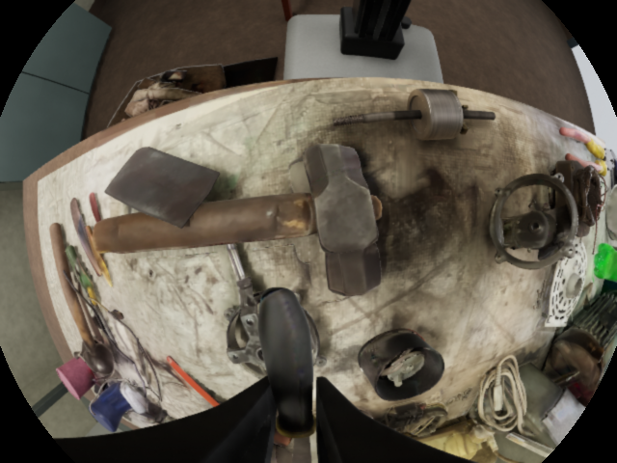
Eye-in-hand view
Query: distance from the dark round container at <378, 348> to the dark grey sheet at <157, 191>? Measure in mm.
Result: 238 mm
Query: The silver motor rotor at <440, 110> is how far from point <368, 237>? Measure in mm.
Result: 107 mm
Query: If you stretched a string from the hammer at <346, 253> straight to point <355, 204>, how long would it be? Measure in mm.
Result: 33 mm
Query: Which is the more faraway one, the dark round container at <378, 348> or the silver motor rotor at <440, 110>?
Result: the dark round container
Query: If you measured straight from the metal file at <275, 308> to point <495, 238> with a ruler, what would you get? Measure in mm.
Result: 204 mm
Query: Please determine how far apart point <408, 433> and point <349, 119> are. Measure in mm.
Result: 407 mm
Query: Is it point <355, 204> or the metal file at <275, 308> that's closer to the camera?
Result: the metal file at <275, 308>
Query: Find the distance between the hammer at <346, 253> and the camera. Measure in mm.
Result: 150 mm
